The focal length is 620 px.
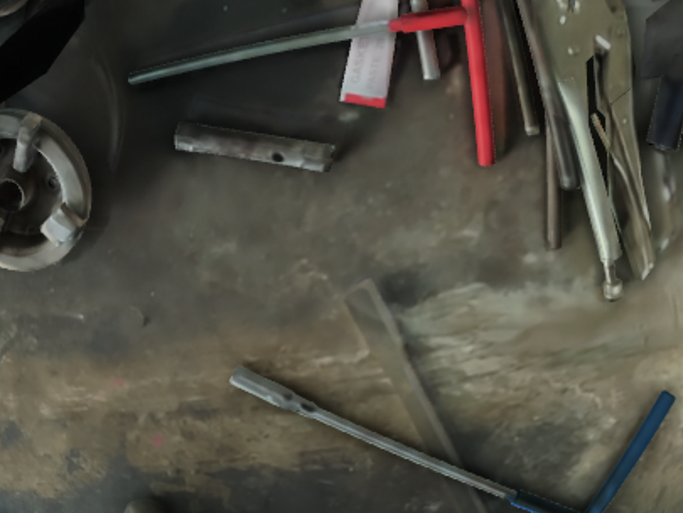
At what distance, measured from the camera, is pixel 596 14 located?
0.36 m

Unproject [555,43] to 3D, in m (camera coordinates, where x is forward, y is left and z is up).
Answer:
(0.353, -0.133, 0.131)

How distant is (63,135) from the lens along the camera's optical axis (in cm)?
37.0

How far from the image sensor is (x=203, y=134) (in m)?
0.39

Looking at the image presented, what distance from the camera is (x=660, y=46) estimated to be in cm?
35.4

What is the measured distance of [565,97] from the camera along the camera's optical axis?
1.175 feet

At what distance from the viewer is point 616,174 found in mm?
371

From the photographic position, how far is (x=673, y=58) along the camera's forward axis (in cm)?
35.5

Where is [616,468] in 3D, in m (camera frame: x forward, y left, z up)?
(0.415, -0.206, -0.158)

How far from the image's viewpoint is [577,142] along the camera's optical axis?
366mm

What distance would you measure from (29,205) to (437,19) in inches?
11.80

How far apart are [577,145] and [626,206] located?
5.4 cm

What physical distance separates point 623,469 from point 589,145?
0.24 metres
